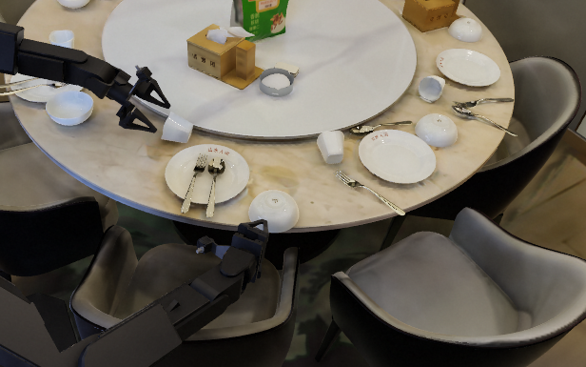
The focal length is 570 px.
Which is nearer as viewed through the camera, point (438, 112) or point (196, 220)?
point (196, 220)

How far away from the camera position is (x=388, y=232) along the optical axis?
209.5cm

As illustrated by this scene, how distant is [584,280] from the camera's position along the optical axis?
1315mm

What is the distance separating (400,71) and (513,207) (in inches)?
42.37

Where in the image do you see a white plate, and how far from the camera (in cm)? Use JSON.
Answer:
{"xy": [386, 152], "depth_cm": 152.0}

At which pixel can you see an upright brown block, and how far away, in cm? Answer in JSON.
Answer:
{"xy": [244, 50], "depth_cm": 157.6}

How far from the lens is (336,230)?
2.278 metres

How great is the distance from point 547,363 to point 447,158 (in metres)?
0.950

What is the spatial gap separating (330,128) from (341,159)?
0.368ft

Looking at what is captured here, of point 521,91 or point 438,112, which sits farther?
point 521,91

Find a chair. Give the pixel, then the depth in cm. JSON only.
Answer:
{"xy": [438, 289], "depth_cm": 160.3}

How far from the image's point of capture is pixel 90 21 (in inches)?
73.01

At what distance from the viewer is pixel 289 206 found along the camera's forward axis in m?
1.311

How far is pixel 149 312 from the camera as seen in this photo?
0.917m

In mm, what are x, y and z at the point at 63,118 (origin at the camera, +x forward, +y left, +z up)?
(1449, 583, 164)

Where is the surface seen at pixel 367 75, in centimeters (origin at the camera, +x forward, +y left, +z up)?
(172.6, -22.6, 32.5)

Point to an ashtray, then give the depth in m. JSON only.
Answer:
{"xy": [280, 87], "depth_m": 1.615}

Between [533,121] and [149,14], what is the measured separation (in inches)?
52.98

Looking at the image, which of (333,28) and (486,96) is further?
(333,28)

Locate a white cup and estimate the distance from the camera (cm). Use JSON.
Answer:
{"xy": [178, 128], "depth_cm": 144.8}

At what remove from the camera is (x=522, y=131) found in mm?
2022

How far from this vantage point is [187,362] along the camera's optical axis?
1.137 m

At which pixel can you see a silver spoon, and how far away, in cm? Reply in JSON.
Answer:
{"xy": [216, 171], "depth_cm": 141.1}
